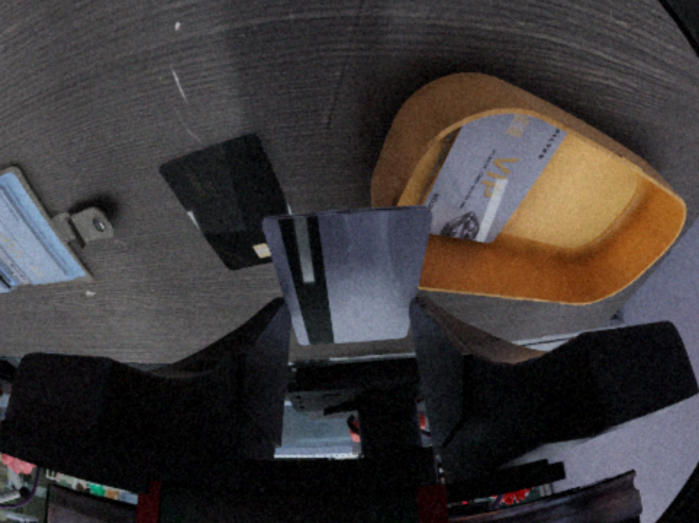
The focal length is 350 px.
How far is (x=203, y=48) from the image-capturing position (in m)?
0.11

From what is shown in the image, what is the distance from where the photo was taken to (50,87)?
0.351 feet

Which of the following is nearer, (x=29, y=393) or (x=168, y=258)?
(x=29, y=393)

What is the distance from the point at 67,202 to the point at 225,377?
0.551ft

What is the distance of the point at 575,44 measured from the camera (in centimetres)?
11.5

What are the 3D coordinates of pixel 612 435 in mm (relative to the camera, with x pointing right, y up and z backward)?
(363, -231, -350)

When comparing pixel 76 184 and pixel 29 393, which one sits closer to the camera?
pixel 29 393

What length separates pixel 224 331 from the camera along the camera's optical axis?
276 mm

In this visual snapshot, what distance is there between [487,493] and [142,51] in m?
0.18

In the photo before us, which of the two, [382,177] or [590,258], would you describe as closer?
[382,177]

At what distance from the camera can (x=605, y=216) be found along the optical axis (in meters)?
0.20

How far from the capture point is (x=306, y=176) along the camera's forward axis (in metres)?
0.17

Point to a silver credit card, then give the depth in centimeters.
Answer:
(347,258), 12.4 centimeters

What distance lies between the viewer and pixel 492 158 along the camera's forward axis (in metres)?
0.15

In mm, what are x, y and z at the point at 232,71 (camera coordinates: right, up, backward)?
(-46, 77, -124)

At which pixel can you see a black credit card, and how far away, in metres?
[231,168], 0.159 metres

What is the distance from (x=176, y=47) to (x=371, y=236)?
0.354 ft

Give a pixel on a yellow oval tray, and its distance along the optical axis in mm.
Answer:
(560, 225), 201 mm

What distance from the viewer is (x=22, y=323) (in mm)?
248

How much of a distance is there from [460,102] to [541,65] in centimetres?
6.1
